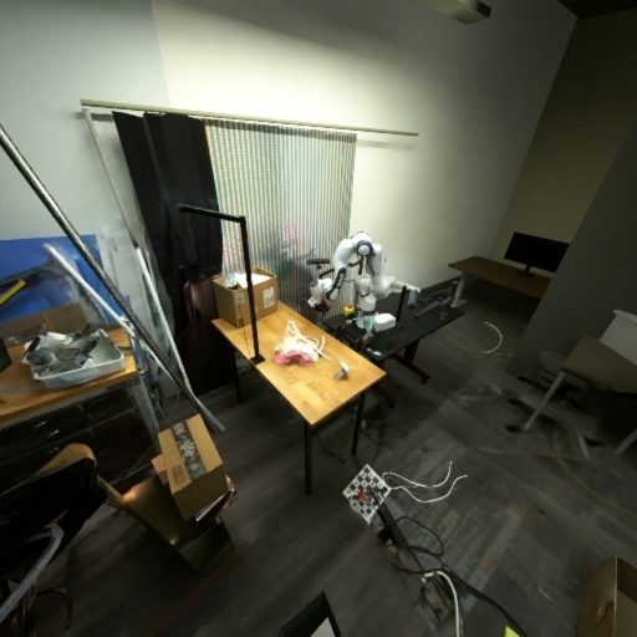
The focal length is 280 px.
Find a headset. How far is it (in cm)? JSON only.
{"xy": [375, 330], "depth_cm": 194.7}
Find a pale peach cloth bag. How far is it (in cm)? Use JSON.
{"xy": [289, 335], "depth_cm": 184.4}
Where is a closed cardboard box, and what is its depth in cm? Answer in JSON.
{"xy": [187, 479], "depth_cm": 118.7}
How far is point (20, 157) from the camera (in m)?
1.02
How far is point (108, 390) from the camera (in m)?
1.47
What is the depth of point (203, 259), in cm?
208.2
